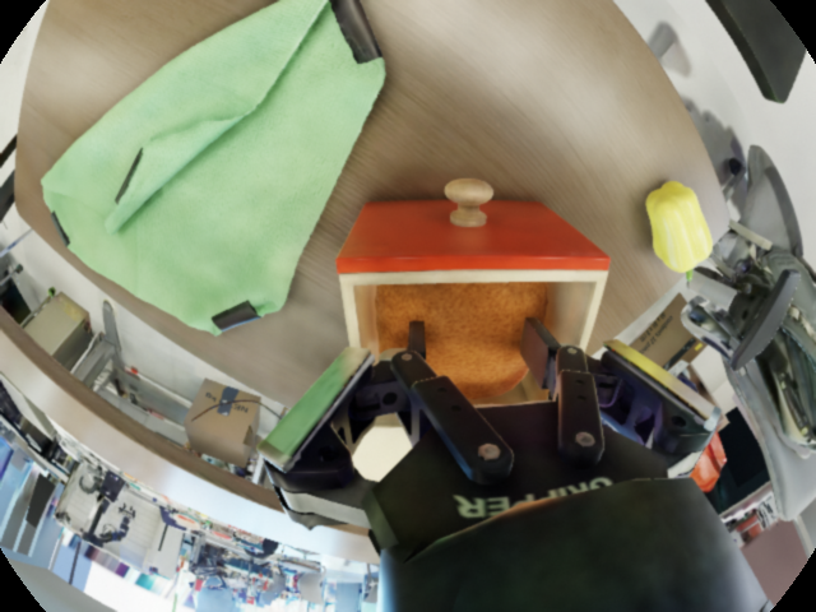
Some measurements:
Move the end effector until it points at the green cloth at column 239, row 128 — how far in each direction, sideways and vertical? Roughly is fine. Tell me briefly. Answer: That's 14 cm to the left and 12 cm up.
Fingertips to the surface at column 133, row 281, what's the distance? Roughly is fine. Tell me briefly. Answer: Approximately 30 cm.
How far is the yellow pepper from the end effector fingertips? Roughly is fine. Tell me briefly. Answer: That's about 16 cm.
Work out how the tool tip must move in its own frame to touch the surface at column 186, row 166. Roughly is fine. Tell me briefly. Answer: Move the gripper 19 cm to the left, 10 cm up and 4 cm forward.
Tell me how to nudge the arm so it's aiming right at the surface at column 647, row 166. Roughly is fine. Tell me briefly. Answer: Shift it 13 cm to the right and 10 cm up.
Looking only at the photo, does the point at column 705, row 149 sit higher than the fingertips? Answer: Yes.
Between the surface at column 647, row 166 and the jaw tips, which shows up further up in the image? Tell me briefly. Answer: In the image, the surface at column 647, row 166 appears further up.
